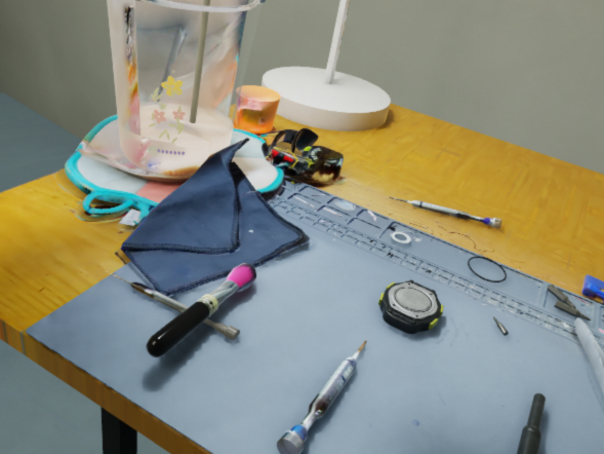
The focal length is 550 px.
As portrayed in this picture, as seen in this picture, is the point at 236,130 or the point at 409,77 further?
the point at 409,77

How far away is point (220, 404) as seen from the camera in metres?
0.29

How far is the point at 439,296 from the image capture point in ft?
1.34

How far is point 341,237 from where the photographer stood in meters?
0.45

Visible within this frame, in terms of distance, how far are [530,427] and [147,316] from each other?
0.760 feet

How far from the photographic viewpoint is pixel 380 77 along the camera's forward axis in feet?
4.46

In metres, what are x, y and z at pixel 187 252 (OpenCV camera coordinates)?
(-0.084, 0.018, 0.401)

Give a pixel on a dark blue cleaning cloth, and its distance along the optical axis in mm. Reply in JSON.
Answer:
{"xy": [217, 206], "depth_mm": 437}

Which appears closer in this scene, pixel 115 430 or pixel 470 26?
pixel 115 430

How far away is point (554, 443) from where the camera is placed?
30.8cm

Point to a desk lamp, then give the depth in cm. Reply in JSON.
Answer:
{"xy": [340, 102], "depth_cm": 66.8}

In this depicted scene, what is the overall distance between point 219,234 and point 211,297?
90 millimetres

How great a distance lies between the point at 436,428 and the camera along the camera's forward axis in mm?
303

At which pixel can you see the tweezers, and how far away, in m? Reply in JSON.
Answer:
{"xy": [594, 350], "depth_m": 0.370}

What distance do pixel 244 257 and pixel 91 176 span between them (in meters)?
0.15

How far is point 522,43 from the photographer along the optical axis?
1137 mm

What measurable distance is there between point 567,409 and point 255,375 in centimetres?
19.0

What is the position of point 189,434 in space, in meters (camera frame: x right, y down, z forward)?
(-0.056, 0.104, 0.275)

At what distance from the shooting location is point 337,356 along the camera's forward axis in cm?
33.8

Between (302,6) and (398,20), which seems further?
(302,6)
